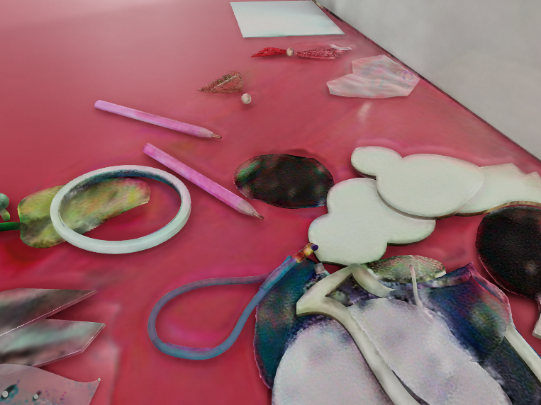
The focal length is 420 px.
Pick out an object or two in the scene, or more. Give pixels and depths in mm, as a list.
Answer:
- cloud shaped cutout (357, 241): 265 mm
- translucent plastic film (388, 72): 495 mm
- off-white oval cutout (415, 183): 312 mm

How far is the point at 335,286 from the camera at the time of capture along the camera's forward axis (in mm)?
227

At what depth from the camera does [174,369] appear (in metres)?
0.198

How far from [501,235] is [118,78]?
0.404m

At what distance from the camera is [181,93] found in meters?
0.441

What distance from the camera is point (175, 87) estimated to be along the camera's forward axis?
452 millimetres

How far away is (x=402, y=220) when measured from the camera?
28.3cm

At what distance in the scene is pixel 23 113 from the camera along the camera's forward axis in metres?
0.396

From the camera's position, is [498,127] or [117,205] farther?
[498,127]

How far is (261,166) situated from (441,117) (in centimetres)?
19.5

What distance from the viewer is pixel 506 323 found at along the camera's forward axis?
206 millimetres

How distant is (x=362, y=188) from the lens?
1.016 feet

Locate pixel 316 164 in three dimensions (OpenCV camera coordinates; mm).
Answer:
(36, -30, 337)

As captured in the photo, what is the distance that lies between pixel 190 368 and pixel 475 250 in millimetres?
186

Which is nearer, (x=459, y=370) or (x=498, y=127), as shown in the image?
(x=459, y=370)

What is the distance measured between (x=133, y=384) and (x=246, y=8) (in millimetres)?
658

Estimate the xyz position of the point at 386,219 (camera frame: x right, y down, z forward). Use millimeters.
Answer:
(77, 11, 283)

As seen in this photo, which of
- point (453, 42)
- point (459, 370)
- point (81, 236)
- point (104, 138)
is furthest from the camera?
point (453, 42)
